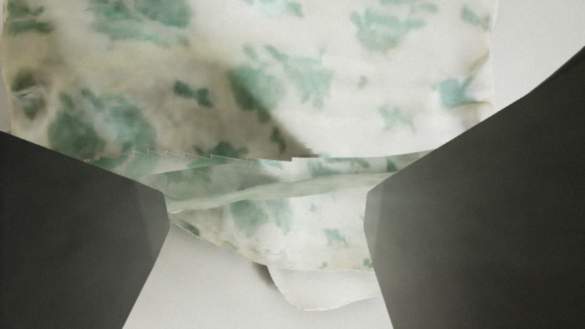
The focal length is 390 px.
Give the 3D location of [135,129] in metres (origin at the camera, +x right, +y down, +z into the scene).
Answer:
(-0.039, -0.009, 0.097)

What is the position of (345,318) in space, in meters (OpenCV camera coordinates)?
(0.024, 0.070, 0.177)

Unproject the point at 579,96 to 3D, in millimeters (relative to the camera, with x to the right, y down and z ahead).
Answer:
(21, -5, 29)

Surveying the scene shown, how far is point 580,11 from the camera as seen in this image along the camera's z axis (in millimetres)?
176

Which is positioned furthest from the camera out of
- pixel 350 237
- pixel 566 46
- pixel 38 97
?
pixel 566 46

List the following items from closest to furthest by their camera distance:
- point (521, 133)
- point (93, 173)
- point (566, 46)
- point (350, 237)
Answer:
point (521, 133) < point (93, 173) < point (350, 237) < point (566, 46)

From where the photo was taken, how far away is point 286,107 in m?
0.100

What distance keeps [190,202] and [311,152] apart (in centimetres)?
6.2

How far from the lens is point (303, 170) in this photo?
0.508 feet

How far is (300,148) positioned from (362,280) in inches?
3.39

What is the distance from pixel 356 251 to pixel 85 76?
0.356 ft

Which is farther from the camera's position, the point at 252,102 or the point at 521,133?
the point at 252,102

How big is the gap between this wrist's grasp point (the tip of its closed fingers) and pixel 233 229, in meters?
0.056

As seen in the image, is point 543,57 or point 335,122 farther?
point 543,57

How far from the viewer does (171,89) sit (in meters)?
0.097

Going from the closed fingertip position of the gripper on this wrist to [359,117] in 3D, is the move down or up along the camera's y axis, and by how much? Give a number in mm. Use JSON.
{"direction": "up", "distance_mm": 24}

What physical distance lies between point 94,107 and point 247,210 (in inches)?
2.86

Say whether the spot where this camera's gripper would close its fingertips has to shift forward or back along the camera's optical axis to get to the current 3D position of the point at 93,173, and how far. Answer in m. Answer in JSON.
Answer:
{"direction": "back", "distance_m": 0.036}

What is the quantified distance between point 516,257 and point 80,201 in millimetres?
61

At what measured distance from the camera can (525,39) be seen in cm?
17.6

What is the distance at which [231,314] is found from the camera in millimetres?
177

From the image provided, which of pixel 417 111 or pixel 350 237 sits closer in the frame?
pixel 417 111

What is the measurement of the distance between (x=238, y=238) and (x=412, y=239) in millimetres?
98

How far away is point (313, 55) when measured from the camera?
0.329ft

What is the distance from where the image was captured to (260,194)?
12.3 centimetres

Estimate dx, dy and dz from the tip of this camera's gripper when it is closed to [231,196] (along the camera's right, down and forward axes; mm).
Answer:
(-13, -1, 28)

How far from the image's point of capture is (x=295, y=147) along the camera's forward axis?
101 mm
